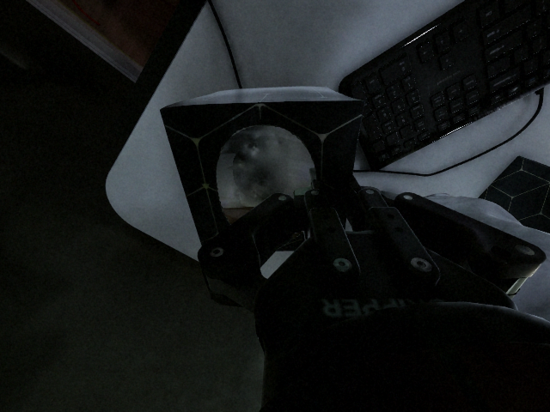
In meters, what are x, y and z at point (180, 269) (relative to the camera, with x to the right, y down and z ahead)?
(-0.191, 0.129, 0.467)

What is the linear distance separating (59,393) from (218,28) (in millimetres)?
452

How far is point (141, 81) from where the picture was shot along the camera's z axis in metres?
0.302

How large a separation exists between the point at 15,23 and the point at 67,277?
0.761 metres

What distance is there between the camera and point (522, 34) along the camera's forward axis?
0.239 metres

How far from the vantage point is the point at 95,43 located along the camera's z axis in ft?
2.680

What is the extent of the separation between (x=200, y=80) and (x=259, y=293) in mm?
297

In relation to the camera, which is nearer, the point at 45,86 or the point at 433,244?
the point at 433,244

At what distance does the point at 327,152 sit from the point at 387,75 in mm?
211

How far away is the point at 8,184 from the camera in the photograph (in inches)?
14.44

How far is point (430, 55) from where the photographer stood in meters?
0.252

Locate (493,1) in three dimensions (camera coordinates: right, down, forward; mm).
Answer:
(234, -218, 226)

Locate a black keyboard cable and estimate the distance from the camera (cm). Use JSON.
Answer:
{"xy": [515, 136], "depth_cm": 29.2}

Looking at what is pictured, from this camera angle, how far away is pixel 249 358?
43.8 cm

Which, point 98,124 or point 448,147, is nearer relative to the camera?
point 448,147

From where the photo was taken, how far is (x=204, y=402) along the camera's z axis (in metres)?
0.345

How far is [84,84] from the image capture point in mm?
650

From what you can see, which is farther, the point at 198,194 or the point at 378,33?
the point at 378,33
